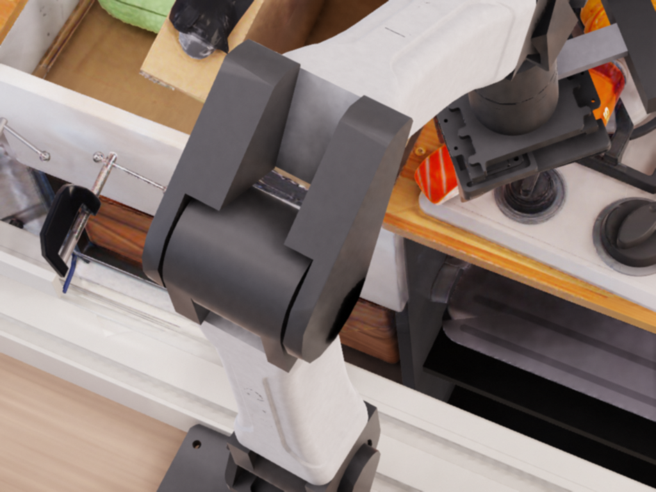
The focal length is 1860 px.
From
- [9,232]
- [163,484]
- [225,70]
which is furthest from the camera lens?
[9,232]

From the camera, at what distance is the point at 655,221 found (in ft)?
4.17

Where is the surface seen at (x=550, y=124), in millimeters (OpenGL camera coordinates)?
(141, 77, -1179)

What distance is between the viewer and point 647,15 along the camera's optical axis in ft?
3.80

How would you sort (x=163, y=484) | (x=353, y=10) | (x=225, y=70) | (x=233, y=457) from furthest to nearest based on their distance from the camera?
(x=353, y=10) → (x=163, y=484) → (x=233, y=457) → (x=225, y=70)

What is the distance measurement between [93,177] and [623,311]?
0.46 m

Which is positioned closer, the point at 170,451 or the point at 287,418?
the point at 287,418

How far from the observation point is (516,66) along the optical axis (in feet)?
3.35

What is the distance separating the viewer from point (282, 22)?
52.34 inches

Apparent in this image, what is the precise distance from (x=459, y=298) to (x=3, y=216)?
451mm

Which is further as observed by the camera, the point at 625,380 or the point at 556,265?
the point at 625,380

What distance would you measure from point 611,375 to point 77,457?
458 mm

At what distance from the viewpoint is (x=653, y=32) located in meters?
1.15

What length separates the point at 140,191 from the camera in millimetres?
1487

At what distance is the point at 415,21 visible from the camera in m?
0.93

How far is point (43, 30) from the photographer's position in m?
1.49

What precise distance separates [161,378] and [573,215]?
12.11 inches

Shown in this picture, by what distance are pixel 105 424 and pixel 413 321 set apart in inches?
13.26

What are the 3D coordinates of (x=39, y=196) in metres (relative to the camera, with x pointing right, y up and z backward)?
(-0.252, 0.043, -1.626)

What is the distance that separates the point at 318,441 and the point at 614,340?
52.5cm

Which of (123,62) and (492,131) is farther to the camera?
(123,62)

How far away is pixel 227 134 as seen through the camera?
0.86m

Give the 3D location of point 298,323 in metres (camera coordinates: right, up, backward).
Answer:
(-0.014, -0.035, -0.849)
